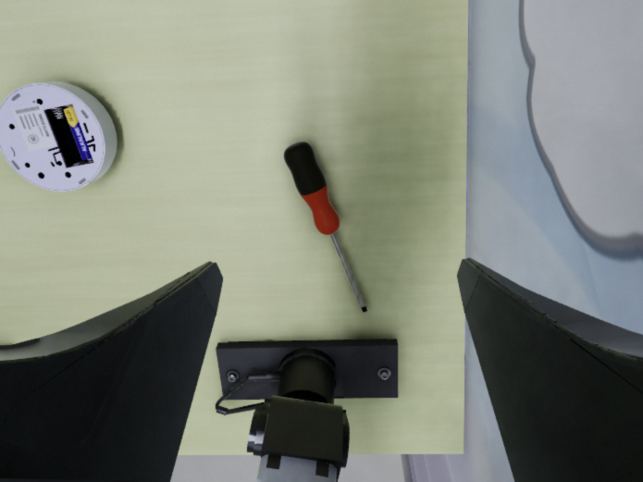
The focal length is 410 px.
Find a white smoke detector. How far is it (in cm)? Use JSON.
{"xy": [28, 118], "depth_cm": 38.2}
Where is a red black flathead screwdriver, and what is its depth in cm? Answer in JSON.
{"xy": [307, 185], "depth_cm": 39.6}
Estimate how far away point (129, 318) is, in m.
0.095
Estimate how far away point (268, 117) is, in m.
0.409
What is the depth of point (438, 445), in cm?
52.3
